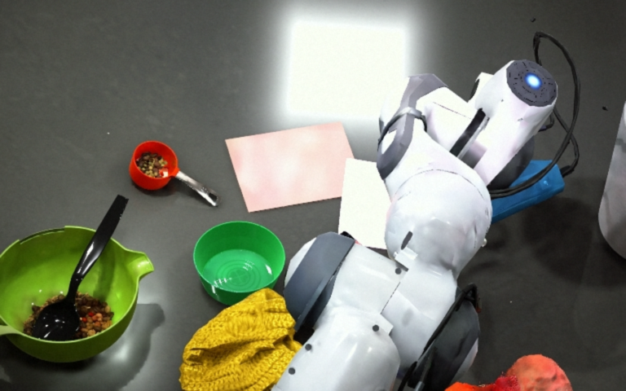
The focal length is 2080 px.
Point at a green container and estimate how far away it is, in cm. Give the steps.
Location: (228, 264)
Opposite edges: (198, 276), (280, 241)
Apparent size = sqrt((280 - 198)^2 + (276 - 241)^2) = 89 px
Actual size ≈ 11.7 cm
Depth = focal length * actual size / apparent size = 2080 * 11.7 / 89 = 273.4 cm
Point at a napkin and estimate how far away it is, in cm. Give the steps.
Location: (279, 163)
Opposite edges: (236, 176), (353, 156)
Apparent size = sqrt((353 - 236)^2 + (176 - 156)^2) = 119 px
Actual size ≈ 16.8 cm
Depth = focal length * actual size / apparent size = 2080 * 16.8 / 119 = 293.6 cm
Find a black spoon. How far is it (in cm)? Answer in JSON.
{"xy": [58, 321], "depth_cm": 265.0}
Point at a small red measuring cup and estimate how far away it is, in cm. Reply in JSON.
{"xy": [151, 181], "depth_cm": 280.6}
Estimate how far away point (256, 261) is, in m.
2.76
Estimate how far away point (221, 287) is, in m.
2.73
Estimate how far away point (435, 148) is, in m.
2.35
